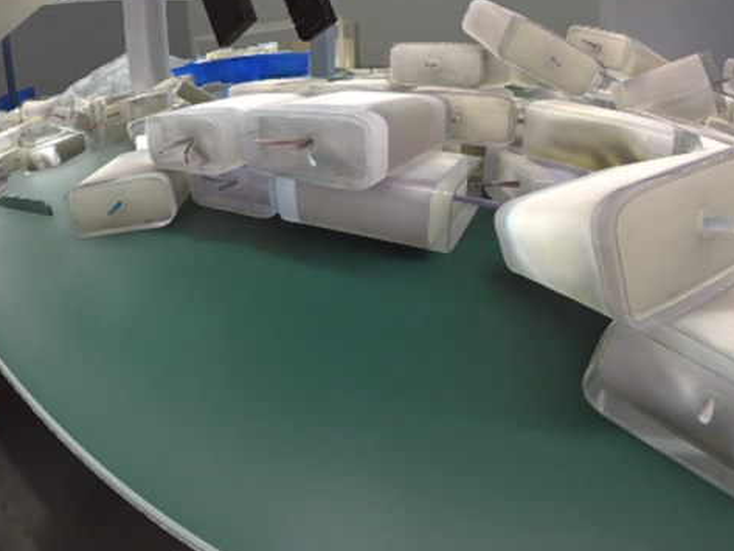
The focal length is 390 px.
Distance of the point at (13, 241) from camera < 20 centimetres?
Yes.
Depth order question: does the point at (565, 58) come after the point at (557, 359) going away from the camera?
Yes.
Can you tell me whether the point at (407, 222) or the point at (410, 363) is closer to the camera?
That's the point at (410, 363).
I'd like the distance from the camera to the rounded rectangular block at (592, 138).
Estimated at 9.3 centimetres.
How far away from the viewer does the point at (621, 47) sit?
Around 12.2 centimetres.
